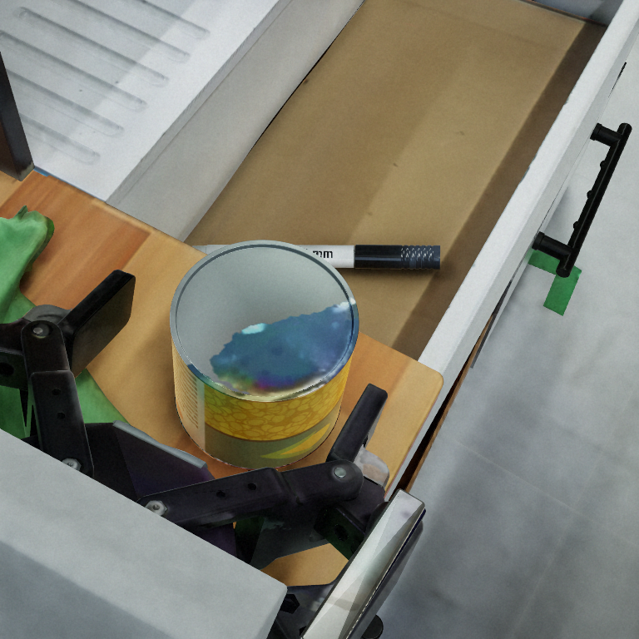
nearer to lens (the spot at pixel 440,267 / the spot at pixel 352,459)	the spot at pixel 352,459
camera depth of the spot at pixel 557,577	96 centimetres
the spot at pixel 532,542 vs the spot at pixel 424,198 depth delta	42 centimetres
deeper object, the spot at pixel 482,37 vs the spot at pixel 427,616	the spot at pixel 427,616
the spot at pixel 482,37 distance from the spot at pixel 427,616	54 centimetres
